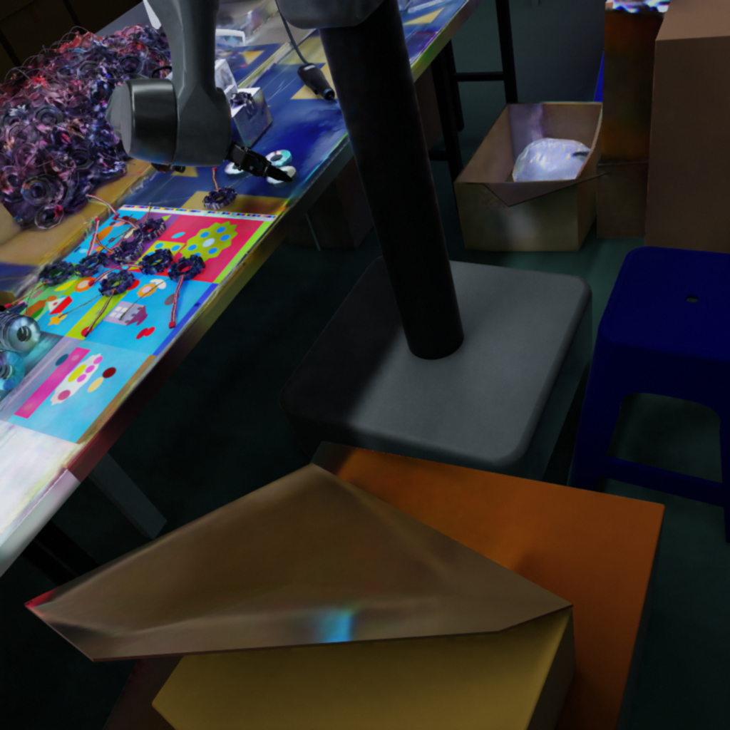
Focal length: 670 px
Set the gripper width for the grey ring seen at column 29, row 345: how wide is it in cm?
6.0 cm wide.
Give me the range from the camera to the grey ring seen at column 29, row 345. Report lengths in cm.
Approximately 110.8 cm.
